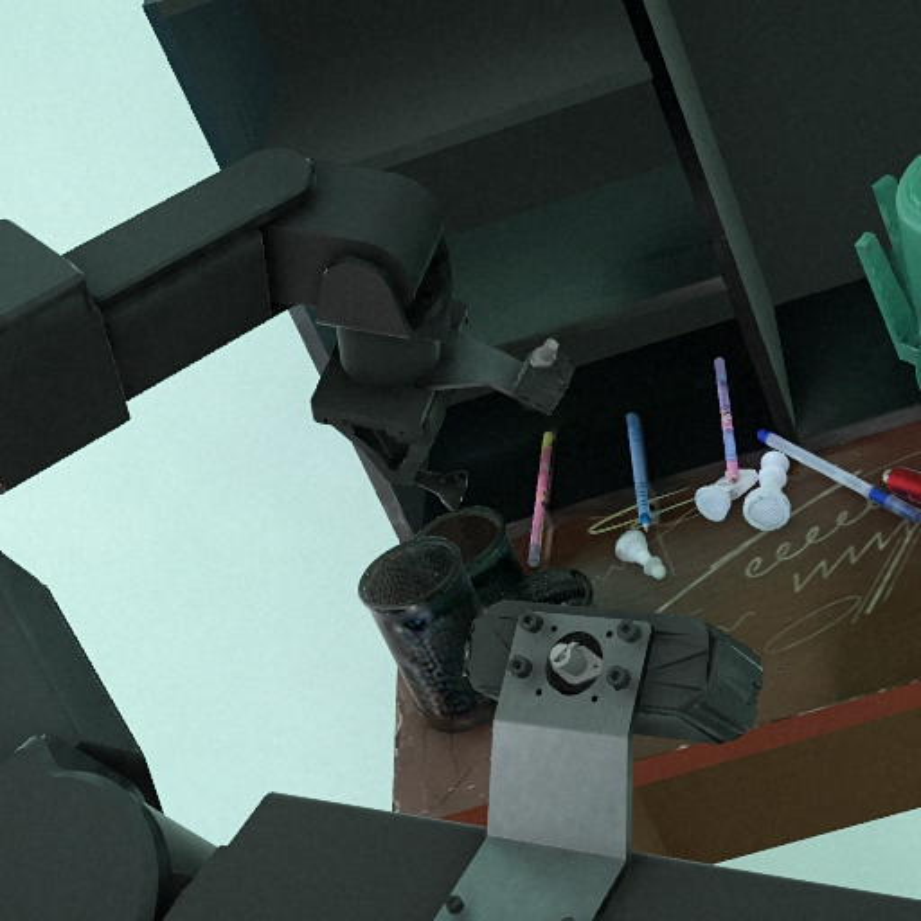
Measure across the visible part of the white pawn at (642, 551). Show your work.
Real size ≈ 3.1 cm
Opposite edges: (619, 538), (661, 563)
Size in pixels = √((661 − 619)² + (563 − 538)²) = 49 px
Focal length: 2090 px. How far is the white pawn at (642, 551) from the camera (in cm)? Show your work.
Depth = focal length × real size ÷ size in pixels = 2090 × 3.1 ÷ 49 = 132.2 cm
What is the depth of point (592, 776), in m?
0.643
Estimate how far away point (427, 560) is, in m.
1.242
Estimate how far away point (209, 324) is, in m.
1.106
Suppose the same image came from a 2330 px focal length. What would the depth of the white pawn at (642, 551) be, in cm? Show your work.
Depth = focal length × real size ÷ size in pixels = 2330 × 3.1 ÷ 49 = 147.4 cm
